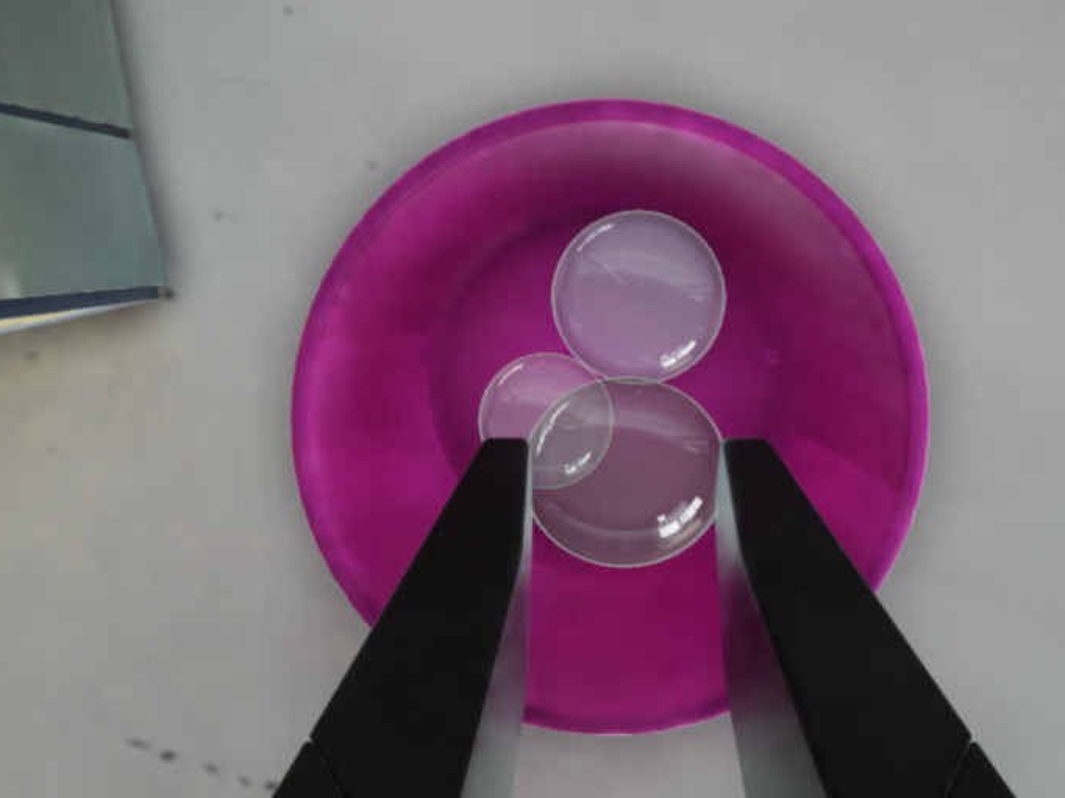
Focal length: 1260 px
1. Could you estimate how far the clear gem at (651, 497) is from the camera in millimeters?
Around 108 mm.
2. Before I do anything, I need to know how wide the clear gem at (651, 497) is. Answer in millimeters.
Roughly 17 mm.
